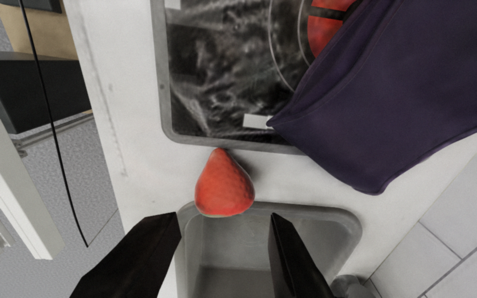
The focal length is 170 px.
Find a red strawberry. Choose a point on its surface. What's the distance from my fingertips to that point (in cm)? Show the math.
Where the fingertips would meet: pixel (222, 226), depth: about 9.5 cm
Red strawberry: pixel (222, 185), depth: about 9.7 cm
Ahead = object depth - fingertip depth = 9.7 - 9.5 = 0.2 cm
Right of the fingertips: about 0.0 cm
Down from the fingertips: about -2.2 cm
Straight-line distance = sqrt(ahead^2 + right^2 + down^2) = sqrt(0.2^2 + 0.0^2 + (-2.2)^2) = 2.2 cm
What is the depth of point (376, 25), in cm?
7.9
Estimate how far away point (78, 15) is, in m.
0.087
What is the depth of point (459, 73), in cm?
8.7
